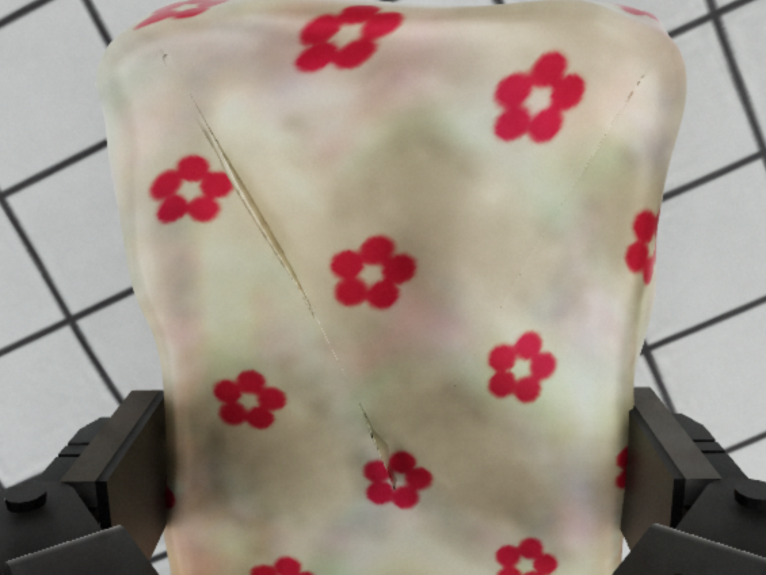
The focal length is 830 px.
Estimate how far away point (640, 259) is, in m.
0.129
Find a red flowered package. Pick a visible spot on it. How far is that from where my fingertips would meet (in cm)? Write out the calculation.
Where the fingertips would meet: pixel (391, 429), depth ≈ 15.5 cm
Red flowered package: pixel (429, 368), depth ≈ 13.4 cm
Ahead = object depth − fingertip depth = 13.4 − 15.5 = -2.1 cm
Right of the fingertips ≈ 0.6 cm
Down from the fingertips ≈ -1.4 cm
Straight-line distance = √(ahead² + right² + down²) = √((-2.1)² + 0.6² + (-1.4)²) = 2.6 cm
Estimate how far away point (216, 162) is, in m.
0.128
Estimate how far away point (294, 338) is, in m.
0.134
